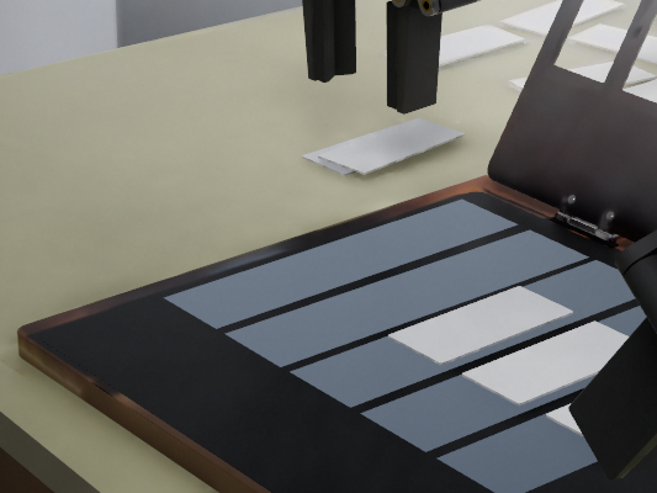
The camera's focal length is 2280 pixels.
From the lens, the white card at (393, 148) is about 1.171 meters away.
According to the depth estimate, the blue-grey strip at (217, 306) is 0.980 meters from the camera.
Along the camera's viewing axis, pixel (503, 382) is 0.905 meters out.
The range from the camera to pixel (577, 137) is 1.065 meters.
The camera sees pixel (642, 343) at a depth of 0.567 meters.
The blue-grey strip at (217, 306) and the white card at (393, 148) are 0.221 meters apart.
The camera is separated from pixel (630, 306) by 0.977 meters.
